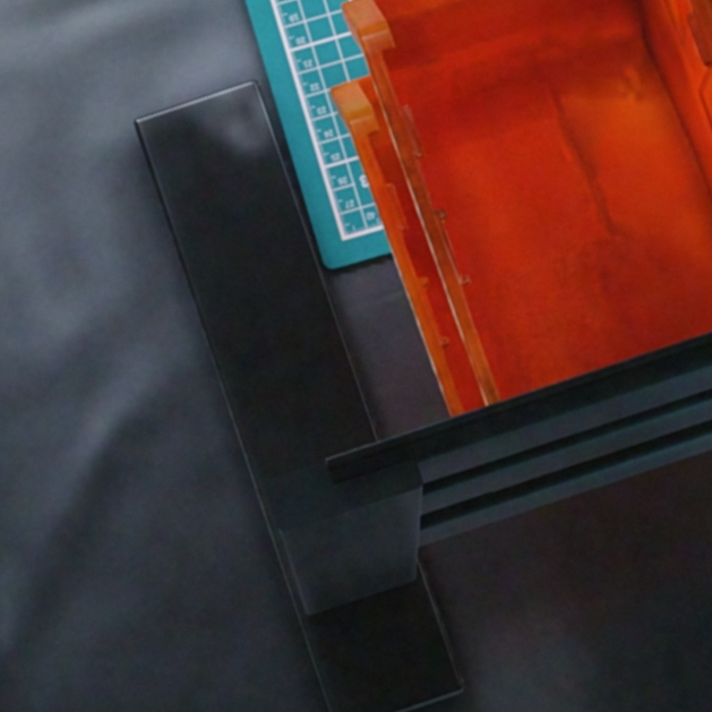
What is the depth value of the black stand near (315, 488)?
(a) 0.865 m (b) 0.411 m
a
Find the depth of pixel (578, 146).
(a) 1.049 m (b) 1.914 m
a
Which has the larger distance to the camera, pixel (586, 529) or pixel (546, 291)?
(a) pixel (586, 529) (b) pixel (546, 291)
a
